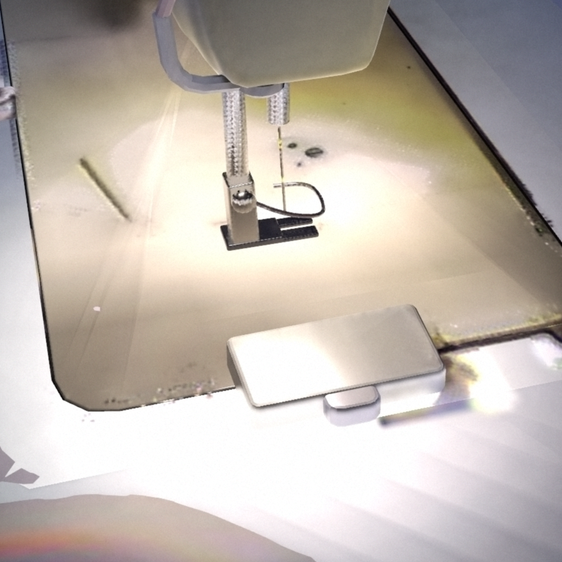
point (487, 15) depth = 19 in
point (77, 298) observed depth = 14 in
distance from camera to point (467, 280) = 14 in
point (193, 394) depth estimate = 12 in
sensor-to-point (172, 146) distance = 16 in
